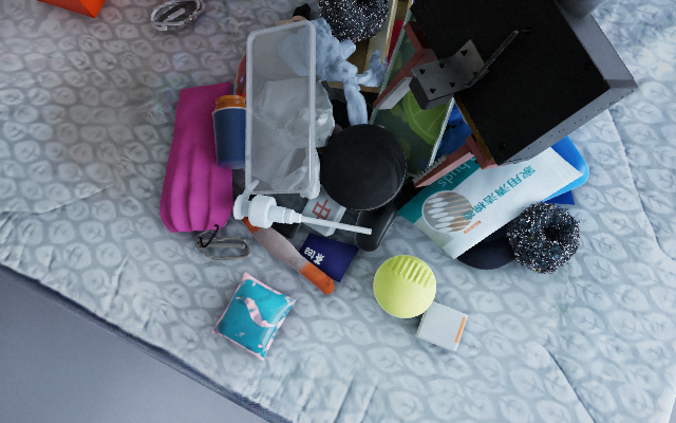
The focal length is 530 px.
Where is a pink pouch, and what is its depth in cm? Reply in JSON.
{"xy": [196, 183], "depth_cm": 50.3}
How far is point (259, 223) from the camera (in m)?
0.476
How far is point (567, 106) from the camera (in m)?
0.322
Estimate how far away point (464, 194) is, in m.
0.452
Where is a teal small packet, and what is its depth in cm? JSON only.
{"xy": [256, 299], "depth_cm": 46.6}
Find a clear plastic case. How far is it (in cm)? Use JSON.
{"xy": [281, 48], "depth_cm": 48.1}
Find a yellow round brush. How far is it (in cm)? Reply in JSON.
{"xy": [396, 280], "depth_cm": 43.9}
